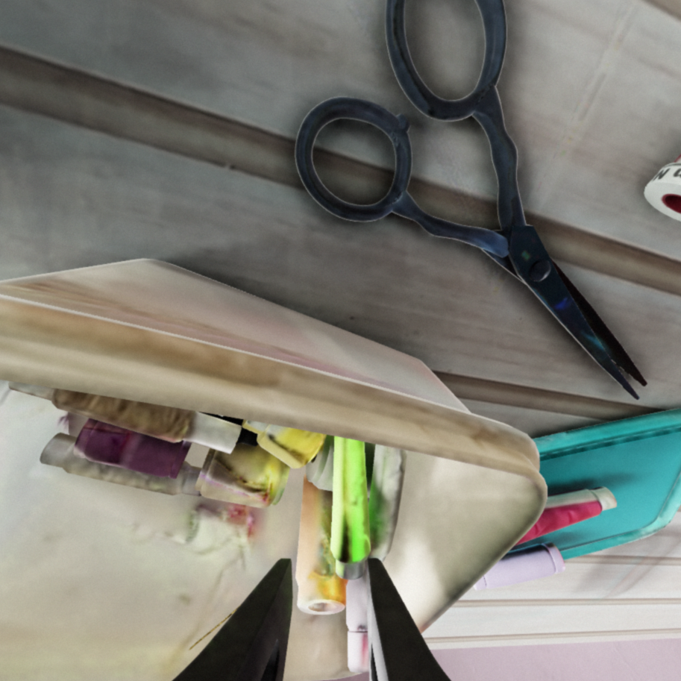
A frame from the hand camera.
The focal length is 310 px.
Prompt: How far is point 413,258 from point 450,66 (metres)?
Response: About 0.044 metres

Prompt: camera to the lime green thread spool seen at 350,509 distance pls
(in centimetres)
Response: About 8.6 centimetres

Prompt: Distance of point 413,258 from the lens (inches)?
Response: About 3.6 inches

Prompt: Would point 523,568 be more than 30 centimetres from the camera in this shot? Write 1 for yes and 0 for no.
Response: 0

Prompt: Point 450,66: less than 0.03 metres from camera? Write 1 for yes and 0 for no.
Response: 0

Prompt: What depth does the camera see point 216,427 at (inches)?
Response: About 3.5 inches

